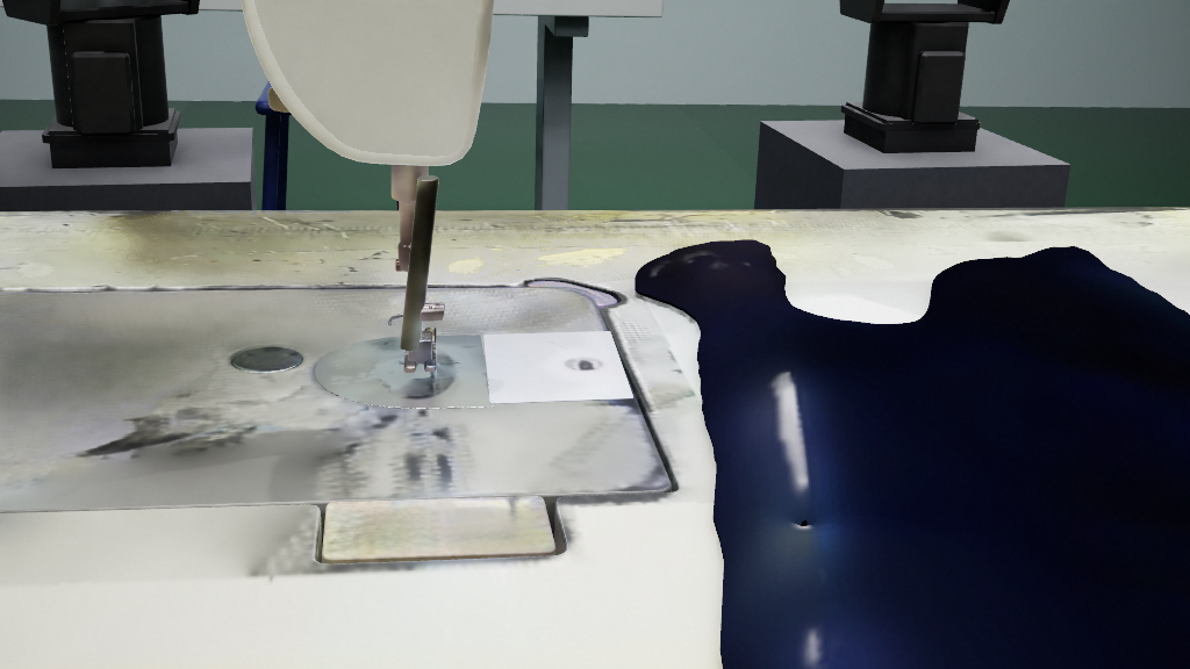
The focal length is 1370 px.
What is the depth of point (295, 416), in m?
0.406
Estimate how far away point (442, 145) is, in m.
0.400
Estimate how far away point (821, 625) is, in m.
0.288
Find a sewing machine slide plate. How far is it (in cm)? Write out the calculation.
Pixel: (518, 373)
Endpoints: (487, 369), (621, 364)
Size in the image = sqrt((621 - 487)^2 + (369 - 364)^2) = 134 px
Actual size: about 4.5 cm
Depth = focal length * actual size / size in the image = 1370 * 4.5 / 134 = 46.0 cm
